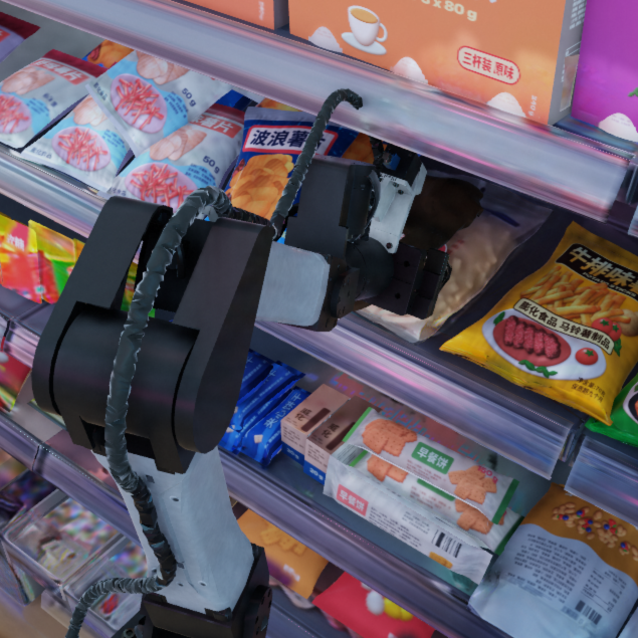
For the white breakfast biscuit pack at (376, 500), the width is 1.8 in.
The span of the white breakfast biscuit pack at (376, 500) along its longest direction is 9.0 in.
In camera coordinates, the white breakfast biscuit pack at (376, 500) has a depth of 44.9 in.
